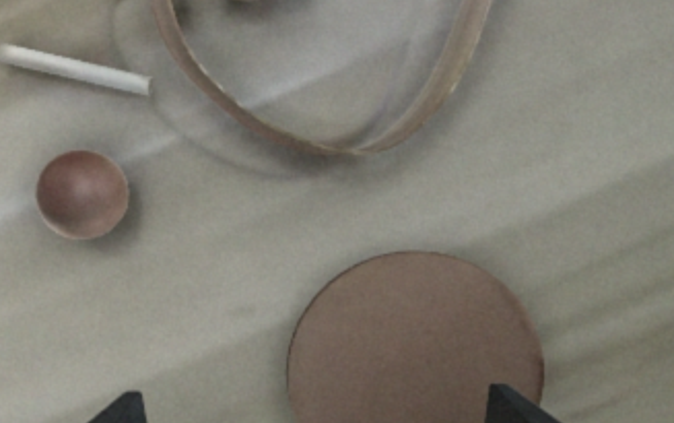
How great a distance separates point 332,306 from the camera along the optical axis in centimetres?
15.6

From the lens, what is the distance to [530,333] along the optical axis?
0.532ft

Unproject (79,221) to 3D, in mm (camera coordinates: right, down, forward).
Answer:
(-64, 3, 129)

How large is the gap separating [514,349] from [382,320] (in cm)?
3.9

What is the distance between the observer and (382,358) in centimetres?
16.0

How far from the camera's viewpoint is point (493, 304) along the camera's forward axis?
0.159 metres

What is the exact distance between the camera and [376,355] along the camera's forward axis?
0.160m

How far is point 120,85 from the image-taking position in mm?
137

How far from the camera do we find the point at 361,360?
16.0 centimetres

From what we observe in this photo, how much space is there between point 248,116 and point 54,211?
5.4cm

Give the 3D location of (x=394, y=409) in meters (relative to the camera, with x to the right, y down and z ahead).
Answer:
(0.016, 0.058, 0.164)

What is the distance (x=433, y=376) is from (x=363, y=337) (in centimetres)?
2.4

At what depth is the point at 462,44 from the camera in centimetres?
13.5
